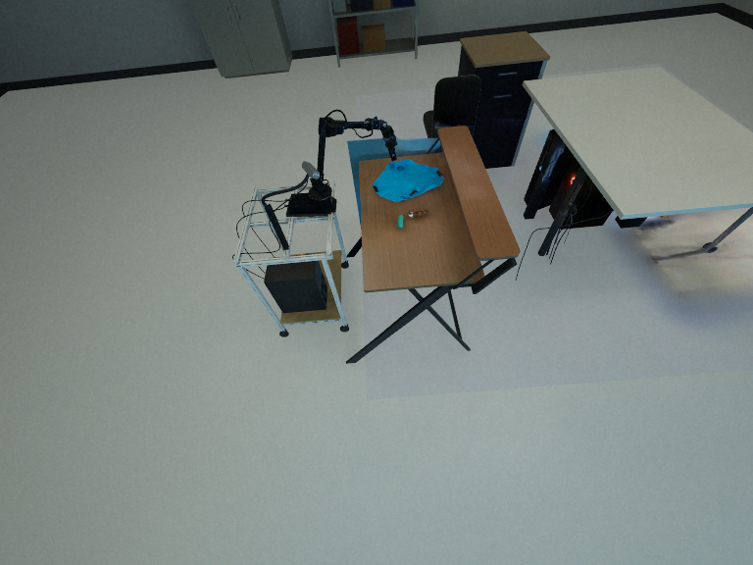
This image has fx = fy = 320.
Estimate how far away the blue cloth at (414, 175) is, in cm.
161.4
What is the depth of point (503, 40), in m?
2.214
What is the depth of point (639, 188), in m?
1.365
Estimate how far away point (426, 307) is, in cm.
131.3
